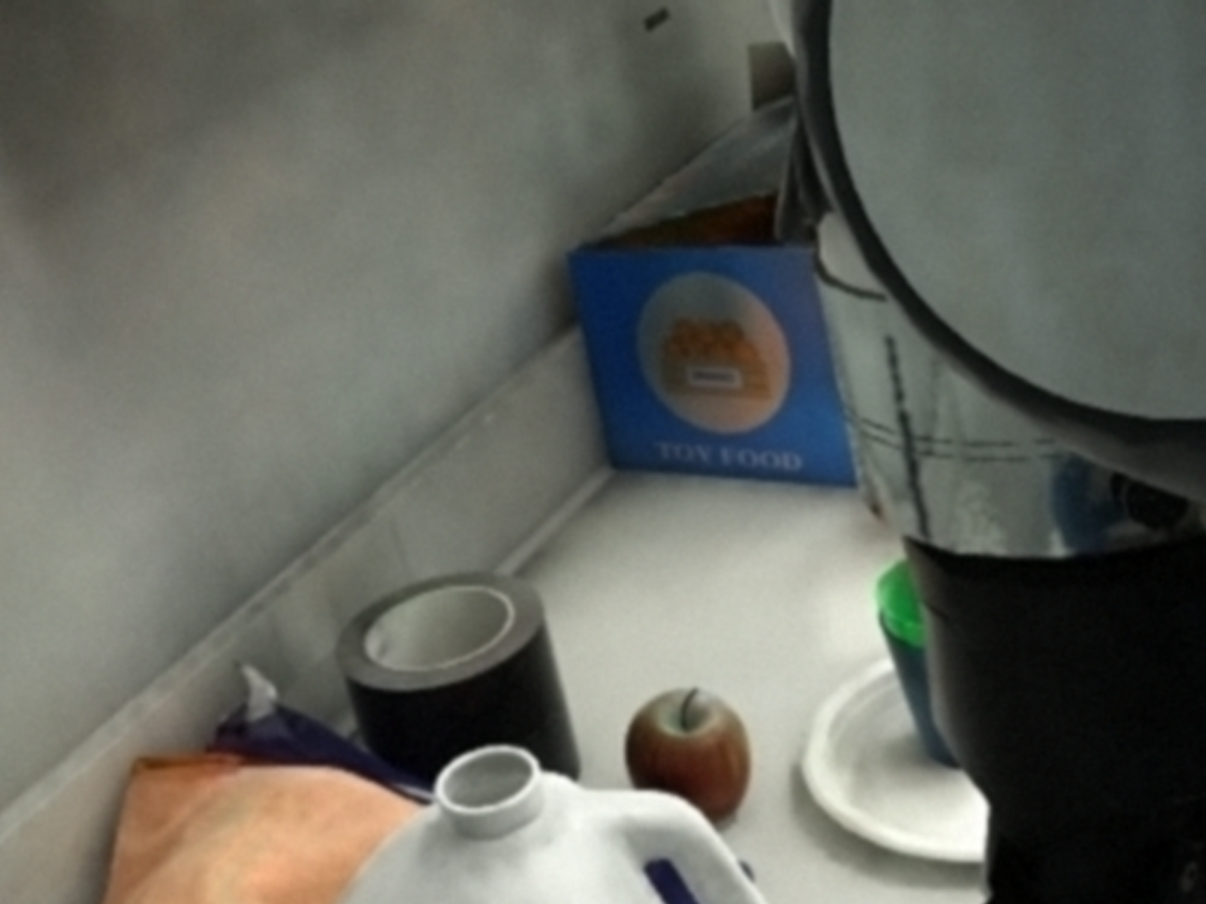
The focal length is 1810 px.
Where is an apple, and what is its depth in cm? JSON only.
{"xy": [704, 734], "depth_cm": 89.3}
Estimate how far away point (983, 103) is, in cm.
16.1
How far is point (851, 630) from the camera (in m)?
1.05
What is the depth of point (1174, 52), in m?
0.15
